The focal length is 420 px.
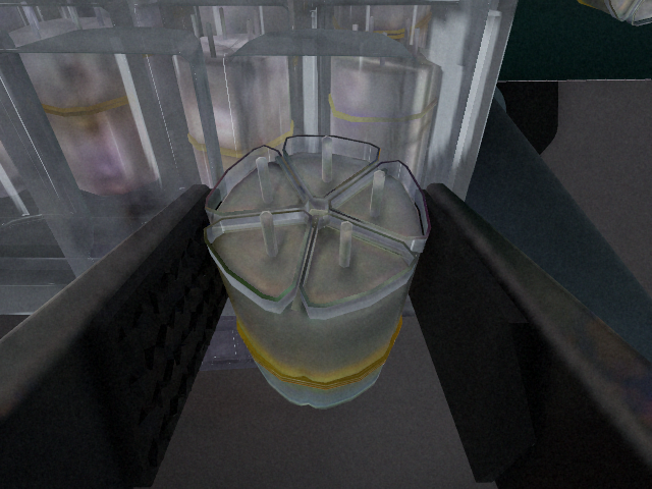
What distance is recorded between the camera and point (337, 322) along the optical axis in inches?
2.69

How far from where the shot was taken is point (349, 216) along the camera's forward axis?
72 mm

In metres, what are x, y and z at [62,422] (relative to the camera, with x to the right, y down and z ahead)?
(-0.024, 0.016, 0.038)

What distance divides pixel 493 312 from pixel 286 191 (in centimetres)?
4.7

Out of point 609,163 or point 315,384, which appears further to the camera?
point 609,163

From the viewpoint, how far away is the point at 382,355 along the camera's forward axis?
0.09m

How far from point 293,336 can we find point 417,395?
1980 millimetres

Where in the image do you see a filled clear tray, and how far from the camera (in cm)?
[501,28], 12.5 cm

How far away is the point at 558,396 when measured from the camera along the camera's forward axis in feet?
0.12

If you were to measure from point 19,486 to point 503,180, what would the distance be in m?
0.69

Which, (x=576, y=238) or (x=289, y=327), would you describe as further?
(x=576, y=238)

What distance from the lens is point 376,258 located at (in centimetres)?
7.2

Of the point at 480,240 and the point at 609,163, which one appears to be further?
the point at 609,163

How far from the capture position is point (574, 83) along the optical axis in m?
0.97

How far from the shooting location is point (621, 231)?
1262 millimetres

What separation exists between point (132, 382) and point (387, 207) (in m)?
0.05

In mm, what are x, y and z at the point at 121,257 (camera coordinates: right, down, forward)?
(-27, 2, 54)

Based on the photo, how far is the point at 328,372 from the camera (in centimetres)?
8.6
